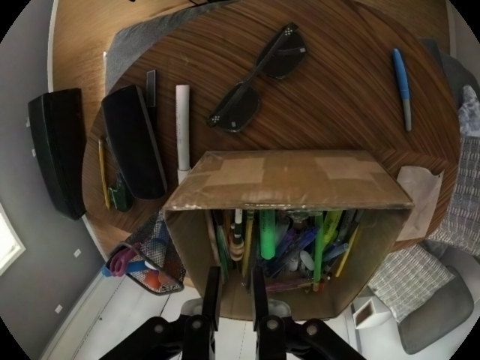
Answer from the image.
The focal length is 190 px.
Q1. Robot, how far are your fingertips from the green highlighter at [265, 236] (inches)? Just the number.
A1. 3.9

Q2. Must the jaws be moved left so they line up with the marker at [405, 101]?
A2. no

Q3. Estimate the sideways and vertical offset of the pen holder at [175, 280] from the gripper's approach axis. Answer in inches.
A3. left 2.8 / down 3.0

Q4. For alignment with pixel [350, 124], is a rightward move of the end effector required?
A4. yes

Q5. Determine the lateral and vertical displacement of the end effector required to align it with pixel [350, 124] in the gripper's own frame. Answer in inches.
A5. right 5.0 / up 3.8

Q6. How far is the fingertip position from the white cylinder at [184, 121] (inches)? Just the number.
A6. 6.5

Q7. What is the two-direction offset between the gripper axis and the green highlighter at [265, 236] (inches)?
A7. right 1.2 / down 1.3

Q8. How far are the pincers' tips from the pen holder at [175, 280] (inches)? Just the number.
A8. 4.6

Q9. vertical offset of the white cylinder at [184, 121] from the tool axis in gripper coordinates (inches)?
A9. up 3.7

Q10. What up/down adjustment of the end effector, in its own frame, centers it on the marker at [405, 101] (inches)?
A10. up 5.3

